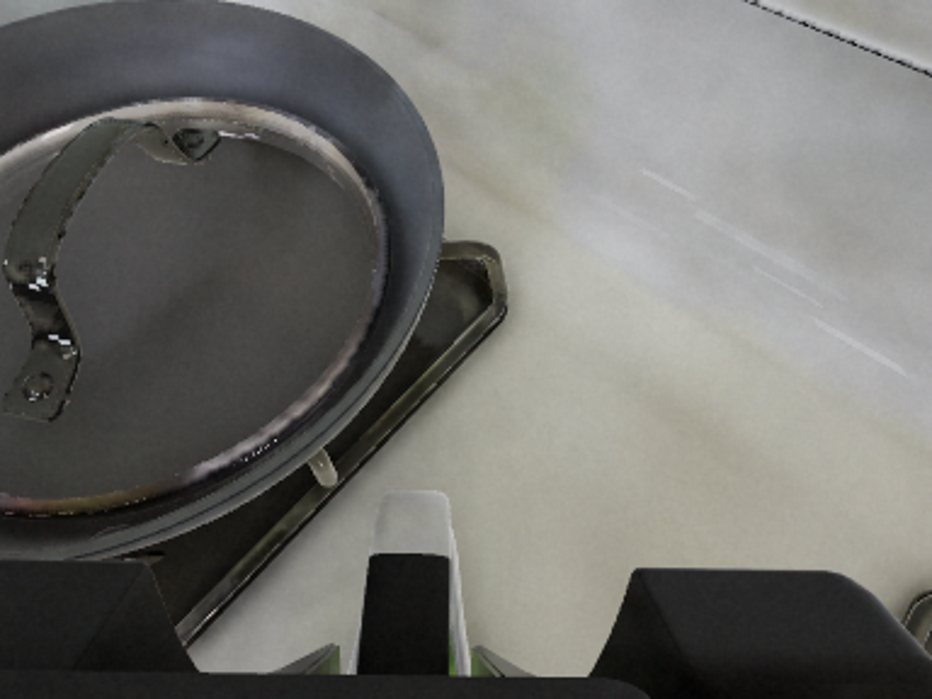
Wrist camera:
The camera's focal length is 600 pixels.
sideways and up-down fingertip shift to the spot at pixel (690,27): Right: 10 centimetres, up: 15 centimetres.
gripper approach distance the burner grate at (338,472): 7 centimetres.
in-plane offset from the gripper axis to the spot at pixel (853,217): Right: 16 centimetres, up: 9 centimetres.
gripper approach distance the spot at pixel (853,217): 11 centimetres.
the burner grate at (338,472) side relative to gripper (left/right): Left.
